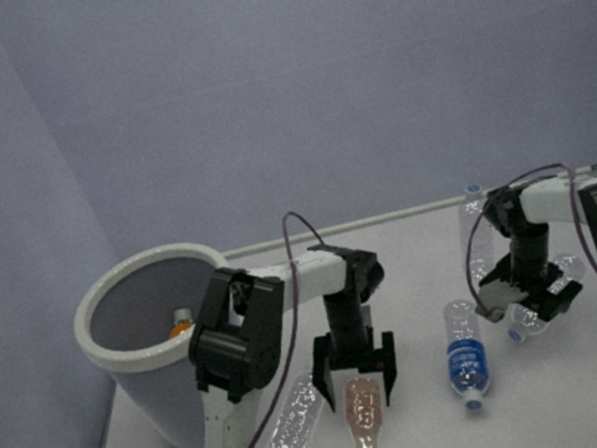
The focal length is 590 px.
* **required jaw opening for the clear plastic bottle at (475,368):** 6.4 centimeters
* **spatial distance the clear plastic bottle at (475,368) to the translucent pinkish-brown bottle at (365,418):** 19.7 centimeters
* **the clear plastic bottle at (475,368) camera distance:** 95.3 centimeters
